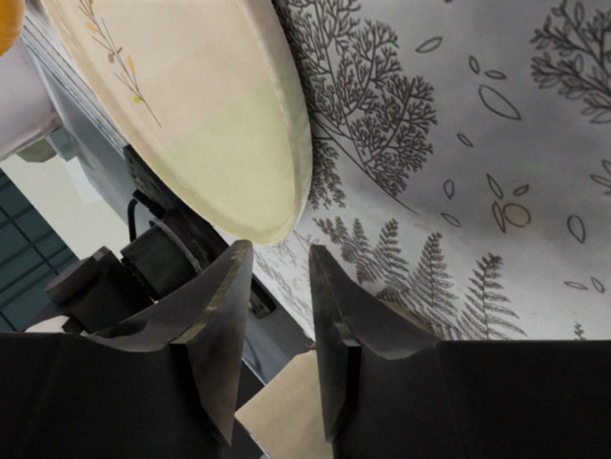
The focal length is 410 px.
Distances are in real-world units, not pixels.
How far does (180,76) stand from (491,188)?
141mm

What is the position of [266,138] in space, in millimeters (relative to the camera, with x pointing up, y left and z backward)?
(36, 16, -164)

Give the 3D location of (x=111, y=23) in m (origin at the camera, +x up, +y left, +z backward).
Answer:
(0.103, 0.097, -0.202)

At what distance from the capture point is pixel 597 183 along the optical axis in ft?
0.303

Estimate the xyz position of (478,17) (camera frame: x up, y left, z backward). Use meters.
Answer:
(0.044, -0.036, -0.087)

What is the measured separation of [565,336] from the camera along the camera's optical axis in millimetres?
129

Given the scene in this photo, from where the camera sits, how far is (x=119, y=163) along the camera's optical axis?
0.469 meters

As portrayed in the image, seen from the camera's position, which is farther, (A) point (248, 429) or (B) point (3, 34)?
(B) point (3, 34)

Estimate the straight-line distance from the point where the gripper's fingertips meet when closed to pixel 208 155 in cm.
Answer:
9.8

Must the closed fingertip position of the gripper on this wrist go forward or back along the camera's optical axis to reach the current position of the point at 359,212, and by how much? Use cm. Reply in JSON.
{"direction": "forward", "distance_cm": 2.2}

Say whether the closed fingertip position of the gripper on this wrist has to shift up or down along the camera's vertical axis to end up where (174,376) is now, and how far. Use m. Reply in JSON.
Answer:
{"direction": "down", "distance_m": 0.022}

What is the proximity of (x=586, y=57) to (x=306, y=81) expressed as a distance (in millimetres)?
81

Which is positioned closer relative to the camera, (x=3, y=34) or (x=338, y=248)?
(x=338, y=248)

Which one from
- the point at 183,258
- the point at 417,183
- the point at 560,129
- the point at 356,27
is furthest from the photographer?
the point at 183,258

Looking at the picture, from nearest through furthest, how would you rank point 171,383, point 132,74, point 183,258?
point 171,383, point 132,74, point 183,258

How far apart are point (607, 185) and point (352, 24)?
71 millimetres

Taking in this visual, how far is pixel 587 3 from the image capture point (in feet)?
0.241

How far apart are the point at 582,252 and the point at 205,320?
0.093m

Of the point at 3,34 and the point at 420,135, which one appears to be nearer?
the point at 420,135

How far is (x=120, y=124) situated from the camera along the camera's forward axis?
11.15 inches

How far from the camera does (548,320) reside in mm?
130

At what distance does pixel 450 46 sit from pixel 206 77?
0.105 metres

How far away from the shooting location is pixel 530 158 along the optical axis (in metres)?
0.099

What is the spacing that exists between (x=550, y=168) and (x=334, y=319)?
0.199ft

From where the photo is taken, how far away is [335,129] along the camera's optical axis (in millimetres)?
144

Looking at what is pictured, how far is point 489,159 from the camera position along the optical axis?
0.108 m

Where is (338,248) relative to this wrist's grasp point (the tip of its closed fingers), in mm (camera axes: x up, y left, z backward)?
(-7, -25, -55)
